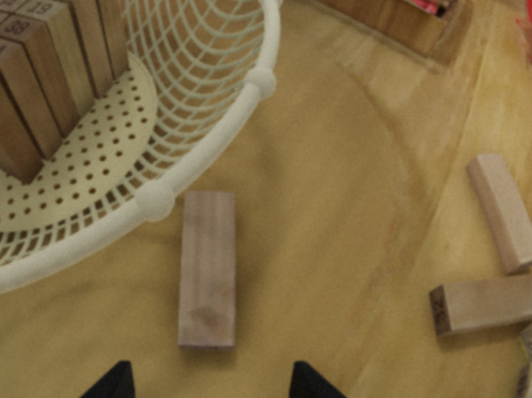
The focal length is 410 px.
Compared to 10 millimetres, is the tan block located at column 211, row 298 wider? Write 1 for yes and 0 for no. 1
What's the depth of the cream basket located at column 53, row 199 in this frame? Estimated at 182 millimetres.
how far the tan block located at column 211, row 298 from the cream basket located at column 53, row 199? The distance is about 89 millimetres.
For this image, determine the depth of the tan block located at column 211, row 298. Maybe 155 millimetres.
